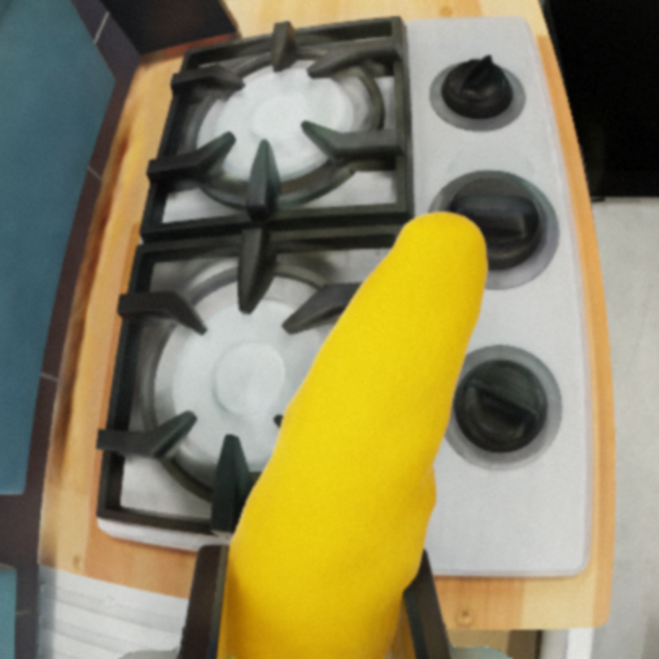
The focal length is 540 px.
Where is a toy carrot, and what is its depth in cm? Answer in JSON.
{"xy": [342, 544], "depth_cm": 8.8}
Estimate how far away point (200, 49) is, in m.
0.295
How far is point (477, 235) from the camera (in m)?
0.088
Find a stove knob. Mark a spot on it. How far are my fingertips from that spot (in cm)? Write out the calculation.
Where the fingertips would meet: pixel (311, 575), depth ~ 11.5 cm
Stove knob: pixel (503, 396), depth ~ 18.4 cm
Ahead = object depth - fingertip depth = 18.4 - 11.5 = 6.9 cm
Right of the fingertips ~ 7.0 cm
Down from the fingertips ~ -3.4 cm
Straight-line distance = sqrt(ahead**2 + right**2 + down**2) = sqrt(6.9**2 + 7.0**2 + (-3.4)**2) = 10.4 cm
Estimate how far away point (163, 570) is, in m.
0.235
